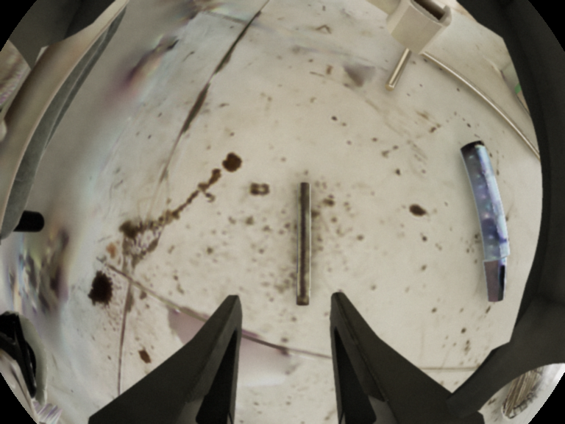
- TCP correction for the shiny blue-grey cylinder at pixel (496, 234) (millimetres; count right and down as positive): [172, -8]
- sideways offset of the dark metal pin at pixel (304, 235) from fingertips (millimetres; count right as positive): 13
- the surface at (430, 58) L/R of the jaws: right
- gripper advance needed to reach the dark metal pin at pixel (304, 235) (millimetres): 56
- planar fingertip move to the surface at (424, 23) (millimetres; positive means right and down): [65, -130]
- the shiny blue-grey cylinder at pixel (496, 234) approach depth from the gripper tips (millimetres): 34
